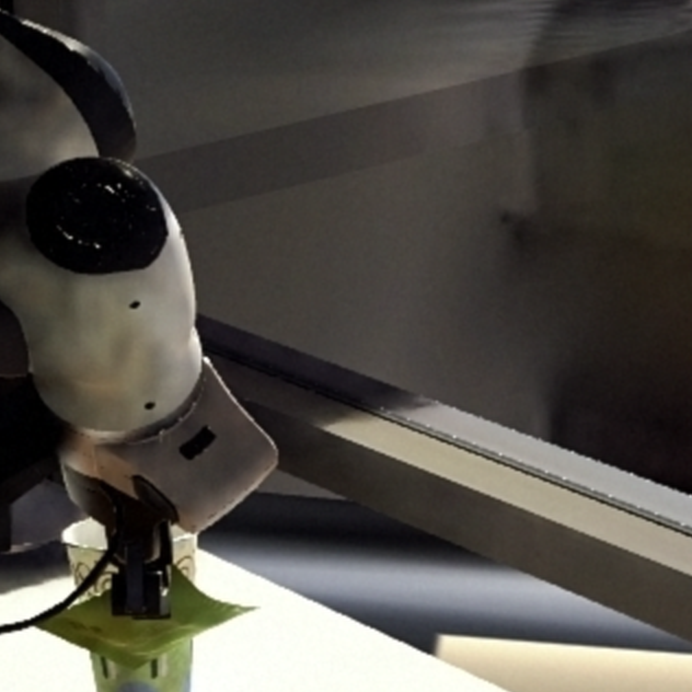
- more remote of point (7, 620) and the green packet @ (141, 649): point (7, 620)
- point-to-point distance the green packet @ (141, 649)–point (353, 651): 1.4 ft
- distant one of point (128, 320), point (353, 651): point (353, 651)
